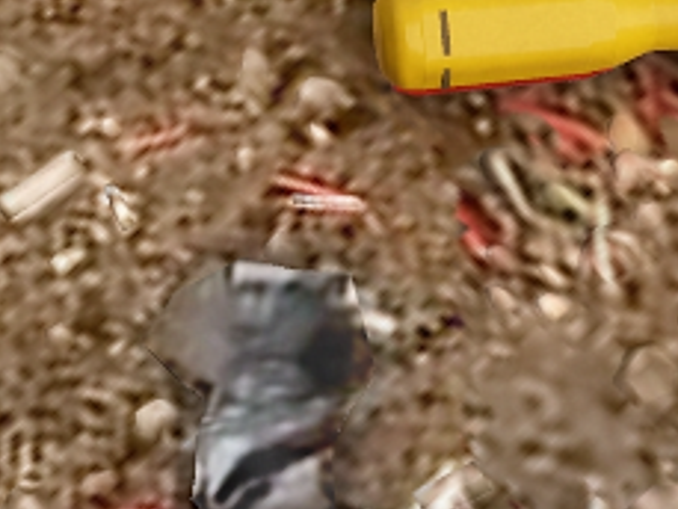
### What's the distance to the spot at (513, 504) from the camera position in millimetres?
425mm

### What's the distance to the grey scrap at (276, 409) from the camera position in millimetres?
424mm

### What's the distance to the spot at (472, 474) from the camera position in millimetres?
424mm

